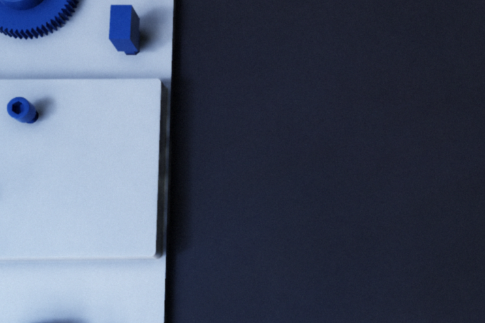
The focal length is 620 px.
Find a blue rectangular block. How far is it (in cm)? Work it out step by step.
Position in the image: (125, 31)
Edges: (124, 4), (124, 52)
Size in the image = 52 - 4 = 48 px
Physical size ≈ 2.8 cm
Depth = focal length × physical size / size in the image = 620 × 2.8 / 48 = 36.2 cm
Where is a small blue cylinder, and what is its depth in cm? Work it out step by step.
Position in the image: (26, 107)
Edges: (9, 101), (35, 120)
Size in the image = √((35 - 9)² + (120 - 101)²) = 32 px
Physical size ≈ 1.8 cm
Depth = focal length × physical size / size in the image = 620 × 1.8 / 32 = 34.9 cm
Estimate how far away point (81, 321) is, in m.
0.354
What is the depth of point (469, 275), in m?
0.369
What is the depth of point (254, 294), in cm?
36.5
